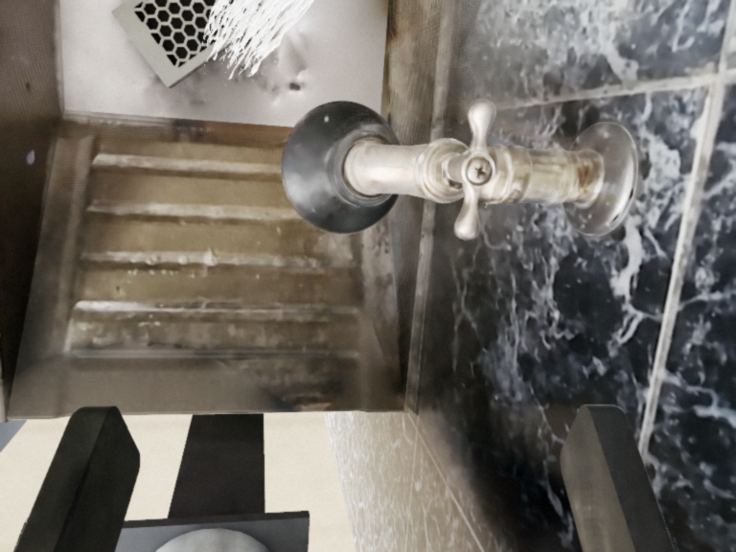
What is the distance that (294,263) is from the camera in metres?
0.654

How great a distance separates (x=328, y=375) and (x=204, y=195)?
0.820 feet

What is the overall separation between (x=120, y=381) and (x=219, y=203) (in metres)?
0.222

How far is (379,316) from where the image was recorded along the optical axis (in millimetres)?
653

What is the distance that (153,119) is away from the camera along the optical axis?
658mm

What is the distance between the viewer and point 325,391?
0.626 metres

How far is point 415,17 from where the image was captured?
600 millimetres

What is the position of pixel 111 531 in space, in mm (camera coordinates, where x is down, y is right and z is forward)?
(47, -47, 103)

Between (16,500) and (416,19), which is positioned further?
(16,500)

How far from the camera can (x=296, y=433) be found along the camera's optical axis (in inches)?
61.11

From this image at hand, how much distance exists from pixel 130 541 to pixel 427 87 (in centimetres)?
54.0

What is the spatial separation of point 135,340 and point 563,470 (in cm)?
56.4

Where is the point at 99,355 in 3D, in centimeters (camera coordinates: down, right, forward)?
(8.3, -28.3, 59.1)

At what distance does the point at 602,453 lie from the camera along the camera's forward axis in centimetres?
9.6

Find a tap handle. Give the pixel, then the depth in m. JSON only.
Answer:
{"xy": [468, 165], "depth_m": 0.229}

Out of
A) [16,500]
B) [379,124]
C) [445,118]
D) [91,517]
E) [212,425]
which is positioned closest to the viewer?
[91,517]

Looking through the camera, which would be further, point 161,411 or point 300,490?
point 300,490

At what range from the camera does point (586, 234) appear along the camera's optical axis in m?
0.312
